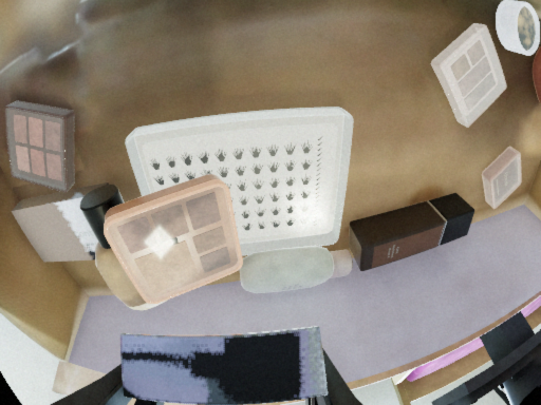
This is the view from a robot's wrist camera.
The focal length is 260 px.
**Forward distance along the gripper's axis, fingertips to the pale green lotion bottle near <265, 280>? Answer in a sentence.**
The along-axis distance from the fingertips to the pale green lotion bottle near <265, 280> works out to 7.7 cm.

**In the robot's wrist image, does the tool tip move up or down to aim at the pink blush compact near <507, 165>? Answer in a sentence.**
To be aimed dead at the pink blush compact near <507, 165>, I should move in my camera view up.

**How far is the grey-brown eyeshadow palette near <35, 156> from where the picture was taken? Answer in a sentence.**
In camera coordinates, the grey-brown eyeshadow palette near <35, 156> has a depth of 12.6 cm.

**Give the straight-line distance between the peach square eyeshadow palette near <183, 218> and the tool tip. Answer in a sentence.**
The peach square eyeshadow palette near <183, 218> is located 7.8 cm from the end effector's fingertips.

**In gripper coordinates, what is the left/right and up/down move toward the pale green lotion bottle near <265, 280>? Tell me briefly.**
It's 1.3 cm to the right and 1.8 cm down.

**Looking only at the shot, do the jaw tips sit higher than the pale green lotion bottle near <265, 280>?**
No.

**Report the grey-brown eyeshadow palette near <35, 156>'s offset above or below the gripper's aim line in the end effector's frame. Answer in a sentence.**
The gripper's vertical error to the grey-brown eyeshadow palette near <35, 156>, expressed in its own frame, is 7.7 cm up.

